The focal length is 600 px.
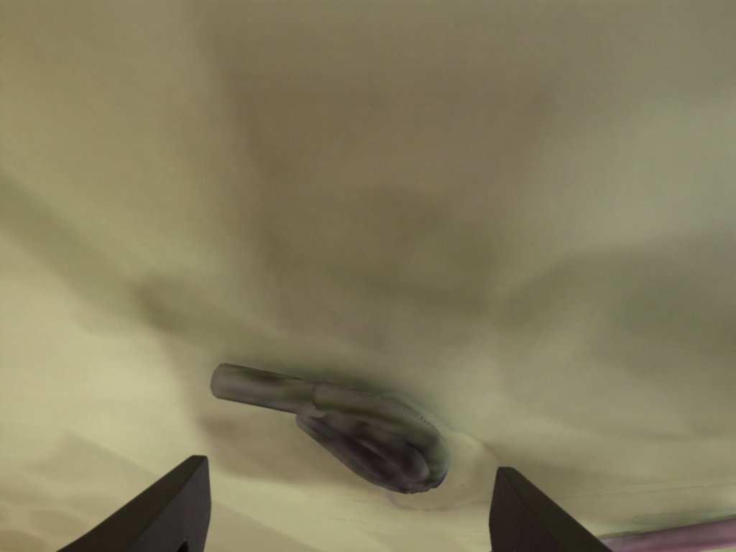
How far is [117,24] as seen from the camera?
65 mm

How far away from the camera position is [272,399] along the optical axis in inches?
4.32

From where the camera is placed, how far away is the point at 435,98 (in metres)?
0.066

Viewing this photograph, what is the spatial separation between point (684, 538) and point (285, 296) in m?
0.112

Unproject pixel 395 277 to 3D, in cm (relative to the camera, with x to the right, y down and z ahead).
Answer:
(0.4, 0.0, 9.0)

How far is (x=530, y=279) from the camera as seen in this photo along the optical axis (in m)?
0.086

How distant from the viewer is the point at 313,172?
7.7 cm

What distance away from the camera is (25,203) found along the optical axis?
88 millimetres

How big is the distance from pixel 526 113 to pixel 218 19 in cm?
3.5

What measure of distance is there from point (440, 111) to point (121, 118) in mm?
40

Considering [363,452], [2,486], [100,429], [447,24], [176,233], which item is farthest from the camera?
[2,486]

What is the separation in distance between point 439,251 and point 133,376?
0.075 m

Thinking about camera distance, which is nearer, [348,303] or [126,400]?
[348,303]

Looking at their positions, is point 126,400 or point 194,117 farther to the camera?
point 126,400

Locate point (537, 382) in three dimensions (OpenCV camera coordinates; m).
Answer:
(0.030, 0.019, 0.106)

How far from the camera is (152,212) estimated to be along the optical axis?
8.6 cm

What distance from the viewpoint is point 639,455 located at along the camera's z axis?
0.398 ft

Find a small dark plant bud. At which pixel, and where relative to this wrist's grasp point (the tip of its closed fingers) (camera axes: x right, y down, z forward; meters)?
(382, 428), offset (0.006, -0.011, -0.001)
